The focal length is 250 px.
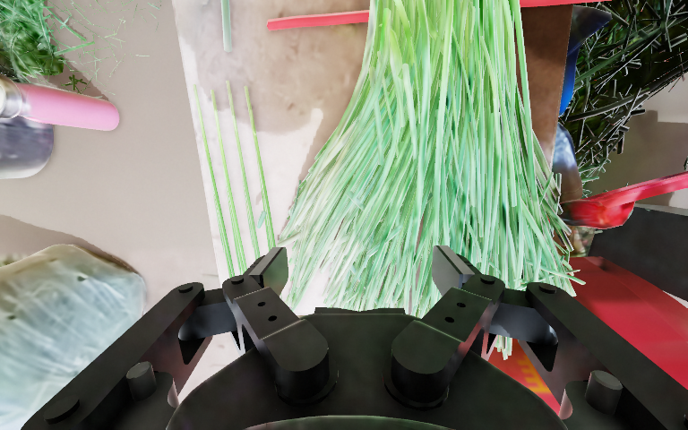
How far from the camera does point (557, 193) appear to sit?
292 mm

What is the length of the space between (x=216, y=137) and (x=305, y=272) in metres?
0.208

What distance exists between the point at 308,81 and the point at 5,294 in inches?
32.12

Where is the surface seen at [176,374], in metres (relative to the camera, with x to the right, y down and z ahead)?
(-0.054, 0.051, 0.080)

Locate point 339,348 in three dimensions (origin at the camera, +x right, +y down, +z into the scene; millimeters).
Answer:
(-1, 37, 67)

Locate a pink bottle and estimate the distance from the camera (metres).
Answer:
(70, 113), 0.519 metres

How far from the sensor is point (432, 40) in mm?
216

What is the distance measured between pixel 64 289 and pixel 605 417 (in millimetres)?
920

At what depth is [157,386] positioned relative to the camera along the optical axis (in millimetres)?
65

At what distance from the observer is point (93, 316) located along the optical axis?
0.606 m

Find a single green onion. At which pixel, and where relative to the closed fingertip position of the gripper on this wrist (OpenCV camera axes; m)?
(256, 254), offset (-0.129, 0.029, 0.188)

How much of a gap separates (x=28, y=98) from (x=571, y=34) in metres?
0.857

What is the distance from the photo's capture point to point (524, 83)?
0.224m

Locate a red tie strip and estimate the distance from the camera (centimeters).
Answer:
[344,20], 26.9 centimeters

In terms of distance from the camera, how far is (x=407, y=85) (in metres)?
0.221

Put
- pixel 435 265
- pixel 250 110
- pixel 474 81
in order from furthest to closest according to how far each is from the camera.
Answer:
pixel 250 110
pixel 474 81
pixel 435 265

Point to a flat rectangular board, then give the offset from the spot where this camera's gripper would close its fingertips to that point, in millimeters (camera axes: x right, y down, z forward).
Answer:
(308, 65), offset (-50, -197, 132)

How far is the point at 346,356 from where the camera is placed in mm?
65

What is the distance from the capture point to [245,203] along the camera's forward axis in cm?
32.7

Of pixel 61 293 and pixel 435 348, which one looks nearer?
pixel 435 348

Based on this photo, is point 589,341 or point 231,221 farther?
point 231,221
